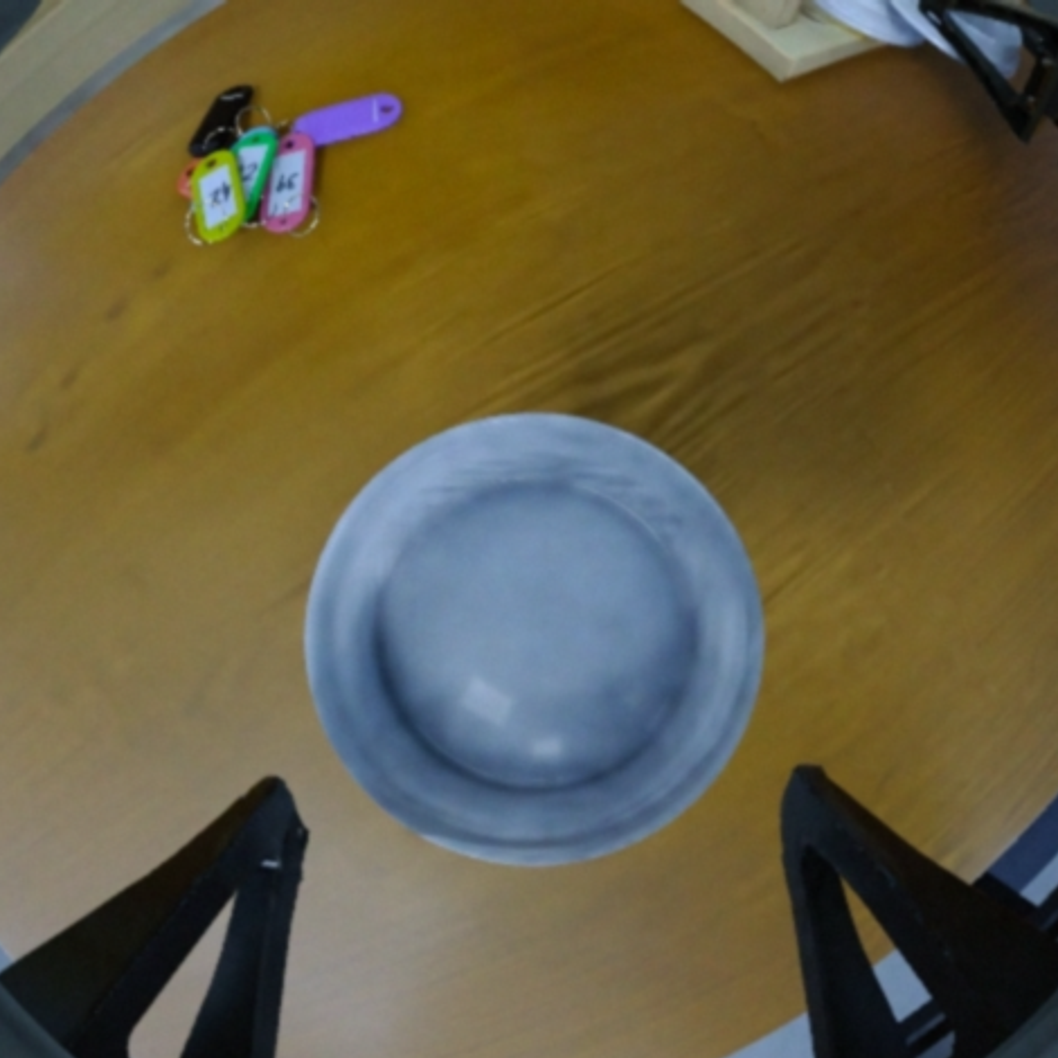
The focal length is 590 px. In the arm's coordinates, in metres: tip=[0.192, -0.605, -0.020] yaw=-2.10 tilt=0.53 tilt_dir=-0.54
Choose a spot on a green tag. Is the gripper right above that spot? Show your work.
Green tag: pixel (259, 154)
Where the gripper would land: (538, 771)
Offset right in the image ≈ -0.108 m
Offset up in the image ≈ 0.212 m
Image right, in the arm's axes = (cos(yaw), sin(yaw)) = (cos(-2.10), sin(-2.10)) = (-0.505, -0.863)
Image up, in the arm's axes = (-sin(yaw), cos(yaw)) = (0.863, -0.505)
Move = offset right × image right + offset up × image up = -0.108 × (-0.505, -0.863) + 0.212 × (0.863, -0.505) = (0.237, -0.014) m
New position = tip + move = (0.192, -0.605) + (0.237, -0.014) = (0.429, -0.619) m
Length of the move = √(0.237² + (-0.014)²) = 0.237 m
Lined up (within 0.02 m)? 0.237 ≥ 0.02, so no
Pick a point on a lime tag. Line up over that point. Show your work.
Lime tag: pixel (212, 205)
Where the gripper would land: (538, 771)
Offset right in the image ≈ -0.124 m
Offset up in the image ≈ 0.187 m
Image right, in the arm's axes = (cos(yaw), sin(yaw)) = (cos(-2.10), sin(-2.10)) = (-0.505, -0.863)
Image up, in the arm's axes = (-sin(yaw), cos(yaw)) = (0.863, -0.505)
Move = offset right × image right + offset up × image up = -0.124 × (-0.505, -0.863) + 0.187 × (0.863, -0.505) = (0.224, 0.013) m
New position = tip + move = (0.192, -0.605) + (0.224, 0.013) = (0.416, -0.592) m
Length of the move = √(0.224² + 0.013²) = 0.224 m
Already lined up (within 0.02 m)? 0.224 ≥ 0.02, so no
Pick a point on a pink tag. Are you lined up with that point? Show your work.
Pink tag: pixel (287, 183)
Where the gripper would land: (538, 771)
Offset right in the image ≈ -0.095 m
Offset up in the image ≈ 0.197 m
Image right, in the arm's axes = (cos(yaw), sin(yaw)) = (cos(-2.10), sin(-2.10)) = (-0.505, -0.863)
Image up, in the arm's axes = (-sin(yaw), cos(yaw)) = (0.863, -0.505)
Move = offset right × image right + offset up × image up = -0.095 × (-0.505, -0.863) + 0.197 × (0.863, -0.505) = (0.218, -0.018) m
New position = tip + move = (0.192, -0.605) + (0.218, -0.018) = (0.410, -0.623) m
Length of the move = √(0.218² + (-0.018)²) = 0.219 m
Lined up (within 0.02 m)? 0.219 ≥ 0.02, so no
